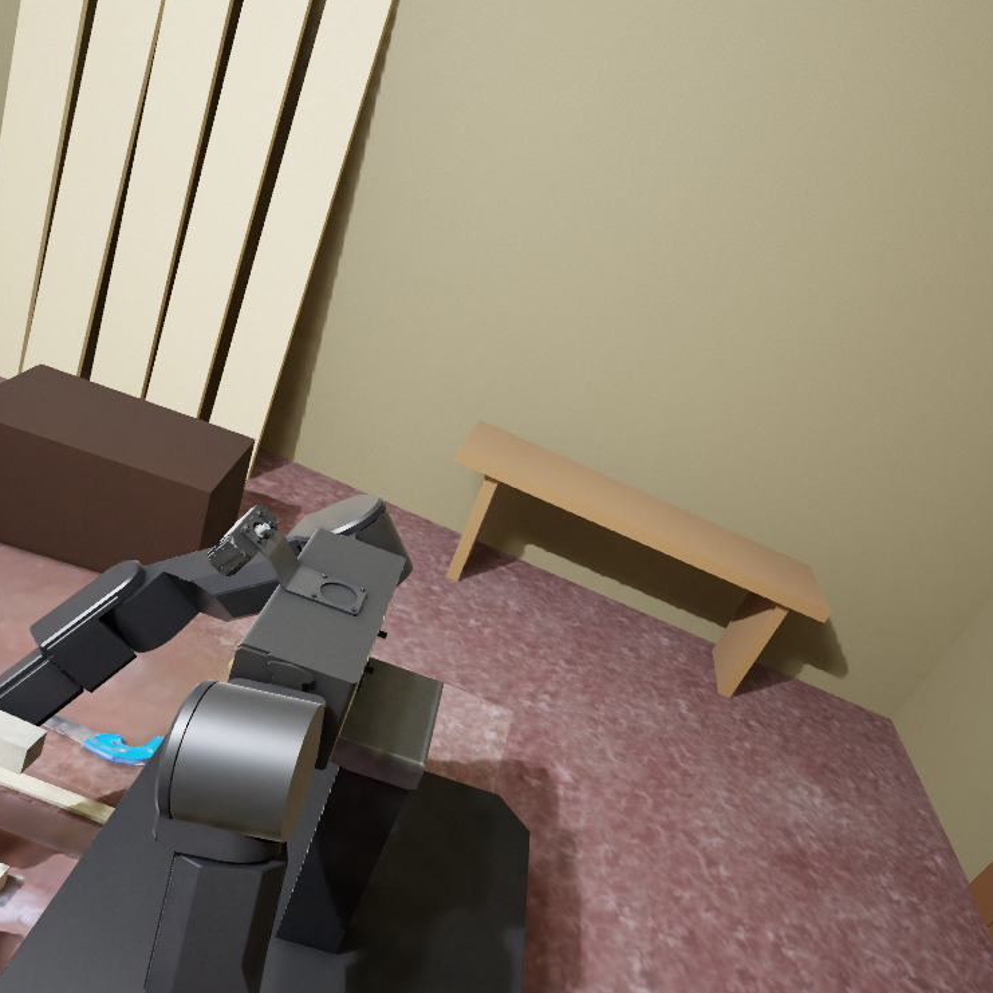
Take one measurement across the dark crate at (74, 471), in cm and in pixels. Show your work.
True span ≈ 46.0 cm
Edges: (64, 562), (116, 390)
Span in the image = √((116 − 64)² + (562 − 390)²) = 180 px
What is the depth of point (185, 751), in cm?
60.0
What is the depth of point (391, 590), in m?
0.859
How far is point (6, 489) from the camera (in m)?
1.687
